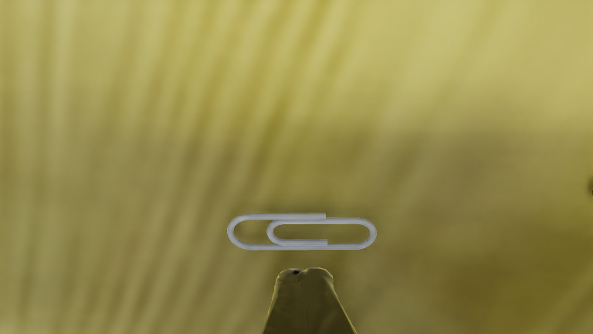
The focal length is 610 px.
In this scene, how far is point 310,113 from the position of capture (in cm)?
10.4

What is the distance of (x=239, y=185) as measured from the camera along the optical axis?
113 millimetres

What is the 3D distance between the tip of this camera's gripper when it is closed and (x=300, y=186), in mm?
19

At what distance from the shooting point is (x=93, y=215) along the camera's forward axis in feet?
0.387

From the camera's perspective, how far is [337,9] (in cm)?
9.3

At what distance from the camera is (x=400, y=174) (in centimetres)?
11.1

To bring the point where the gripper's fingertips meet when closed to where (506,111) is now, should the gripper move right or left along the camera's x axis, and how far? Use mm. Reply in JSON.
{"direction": "right", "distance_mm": 34}

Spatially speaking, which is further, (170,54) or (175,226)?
(175,226)

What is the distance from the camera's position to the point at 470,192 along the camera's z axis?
0.371 ft

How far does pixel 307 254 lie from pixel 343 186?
19 mm

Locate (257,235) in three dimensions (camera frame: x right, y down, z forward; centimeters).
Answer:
(-0.8, 1.3, 12.0)

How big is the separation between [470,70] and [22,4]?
0.231ft

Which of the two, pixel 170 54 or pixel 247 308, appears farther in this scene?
pixel 247 308

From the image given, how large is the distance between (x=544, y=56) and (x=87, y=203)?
8.5 cm

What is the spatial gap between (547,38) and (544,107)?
0.013 metres

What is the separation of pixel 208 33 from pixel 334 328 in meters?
0.048

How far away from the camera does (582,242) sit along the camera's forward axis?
12.0 centimetres

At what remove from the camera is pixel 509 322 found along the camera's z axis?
0.441 feet

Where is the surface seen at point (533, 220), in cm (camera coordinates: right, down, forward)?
(4.5, 1.0, 11.7)

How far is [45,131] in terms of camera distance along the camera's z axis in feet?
0.350

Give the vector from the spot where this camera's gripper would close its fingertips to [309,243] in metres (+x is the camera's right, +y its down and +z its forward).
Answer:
(0.001, -0.007, 0.010)

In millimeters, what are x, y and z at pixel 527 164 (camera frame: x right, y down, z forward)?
(41, 0, 109)
